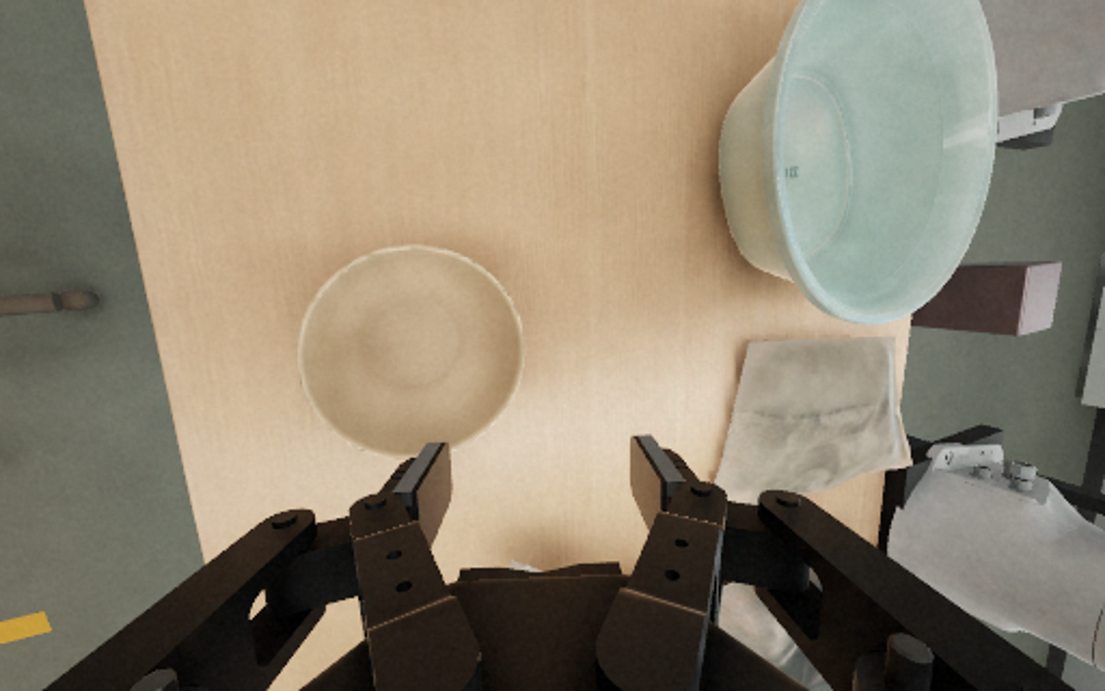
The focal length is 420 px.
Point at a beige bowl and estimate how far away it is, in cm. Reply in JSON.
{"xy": [406, 337], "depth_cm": 23.2}
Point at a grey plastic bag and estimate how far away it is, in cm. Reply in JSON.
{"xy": [812, 443], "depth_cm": 35.7}
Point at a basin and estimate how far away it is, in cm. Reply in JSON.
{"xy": [840, 217], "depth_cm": 36.1}
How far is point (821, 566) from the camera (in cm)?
7.9
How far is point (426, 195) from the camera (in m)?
0.23
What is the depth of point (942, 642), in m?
0.06
